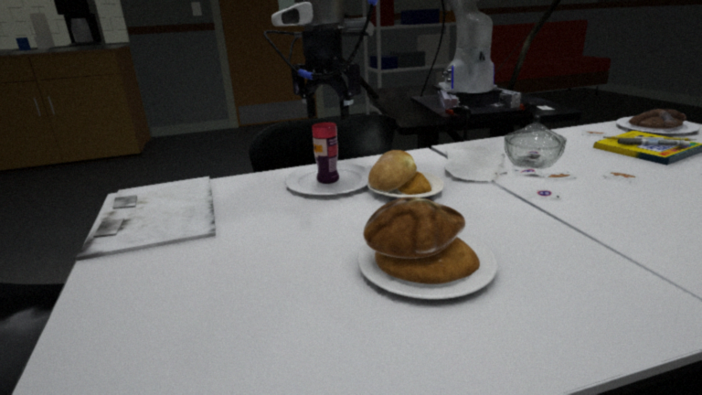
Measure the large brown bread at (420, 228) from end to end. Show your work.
Physical size ~ 11.8 cm
Endpoints: (367, 220), (457, 235)
Size in pixels = sqrt((457 - 367)**2 + (235 - 220)**2) = 91 px
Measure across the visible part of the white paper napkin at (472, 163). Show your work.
Physical size ~ 12.5 cm
Endpoints: (447, 163), (503, 163)
Size in pixels = 503 - 447 = 56 px
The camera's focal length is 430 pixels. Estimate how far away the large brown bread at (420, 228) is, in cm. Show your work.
Distance = focal length * physical size / size in pixels = 430 * 11.8 / 91 = 55.8 cm
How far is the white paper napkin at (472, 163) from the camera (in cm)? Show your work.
Distance = focal length * physical size / size in pixels = 430 * 12.5 / 56 = 96.0 cm
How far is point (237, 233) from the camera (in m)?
0.715
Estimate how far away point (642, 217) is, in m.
0.700
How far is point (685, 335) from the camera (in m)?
0.450
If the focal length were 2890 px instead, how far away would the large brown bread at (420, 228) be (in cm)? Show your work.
Distance = focal length * physical size / size in pixels = 2890 * 11.8 / 91 = 374.7 cm
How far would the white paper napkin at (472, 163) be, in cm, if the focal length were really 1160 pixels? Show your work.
Distance = focal length * physical size / size in pixels = 1160 * 12.5 / 56 = 258.9 cm
